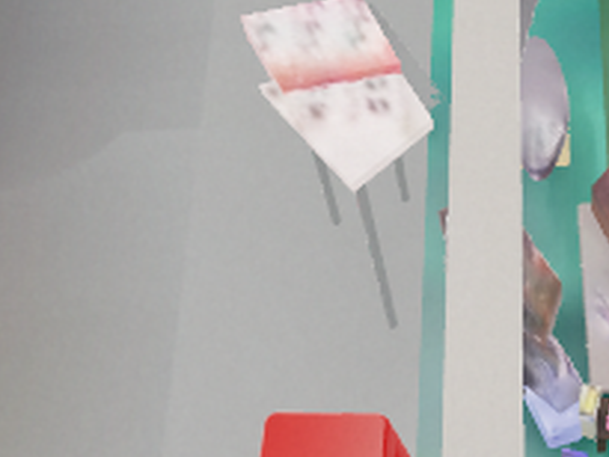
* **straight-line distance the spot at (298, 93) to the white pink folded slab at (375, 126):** 0.21 meters
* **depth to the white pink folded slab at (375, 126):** 3.00 meters
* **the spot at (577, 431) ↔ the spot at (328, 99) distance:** 1.00 meters
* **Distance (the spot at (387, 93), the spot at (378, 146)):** 0.15 meters
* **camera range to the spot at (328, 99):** 3.07 meters
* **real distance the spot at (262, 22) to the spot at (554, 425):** 1.23 meters
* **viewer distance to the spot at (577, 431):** 2.49 meters
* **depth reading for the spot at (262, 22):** 3.18 meters
